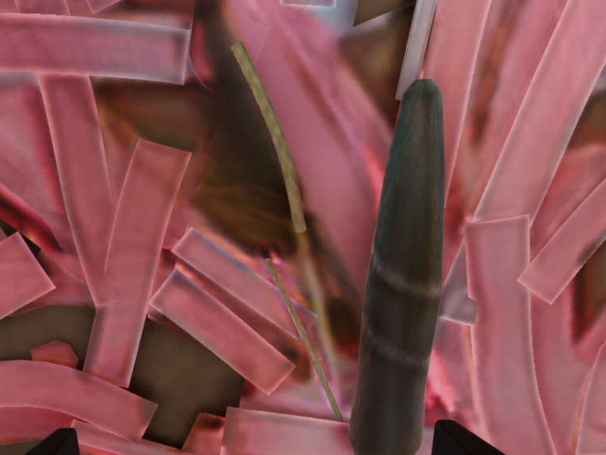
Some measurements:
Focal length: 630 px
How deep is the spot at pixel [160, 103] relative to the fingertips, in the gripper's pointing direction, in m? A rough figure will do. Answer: Around 0.07 meters to go.
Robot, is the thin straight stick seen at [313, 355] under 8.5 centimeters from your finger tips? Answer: yes
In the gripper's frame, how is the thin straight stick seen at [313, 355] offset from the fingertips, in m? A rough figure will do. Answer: You'd move 0.02 meters right, 0.02 meters down and 0.06 meters forward.
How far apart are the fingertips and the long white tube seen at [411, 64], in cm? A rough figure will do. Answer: 10 centimeters away.
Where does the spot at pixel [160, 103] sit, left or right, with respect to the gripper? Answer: Should be left.
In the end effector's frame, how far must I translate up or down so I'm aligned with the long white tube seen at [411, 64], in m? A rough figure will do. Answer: The gripper should go 0.06 meters up.
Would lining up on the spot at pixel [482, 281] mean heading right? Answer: yes
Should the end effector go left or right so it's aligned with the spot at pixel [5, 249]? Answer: Pretty sure it's left.
